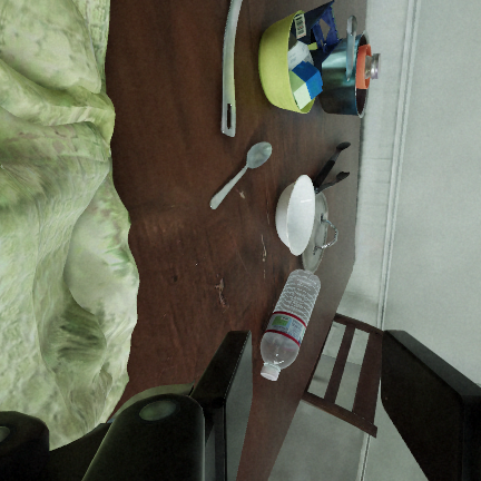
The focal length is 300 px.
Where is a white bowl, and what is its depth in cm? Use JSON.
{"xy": [293, 197], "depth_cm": 54.7}
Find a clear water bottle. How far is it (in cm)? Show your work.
Pixel: (297, 304)
Edges: (271, 367), (309, 270)
Size in the image = sqrt((309 - 271)^2 + (367 - 270)^2) = 104 px
Physical size ≈ 17.9 cm
Distance = focal length * physical size / size in the image = 300 * 17.9 / 104 = 51.6 cm
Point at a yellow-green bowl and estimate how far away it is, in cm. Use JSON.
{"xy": [277, 50], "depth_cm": 36.1}
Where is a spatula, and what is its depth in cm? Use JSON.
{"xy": [233, 10], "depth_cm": 31.6}
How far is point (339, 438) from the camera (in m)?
1.255
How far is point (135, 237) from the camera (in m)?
0.249
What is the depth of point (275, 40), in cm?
36.2
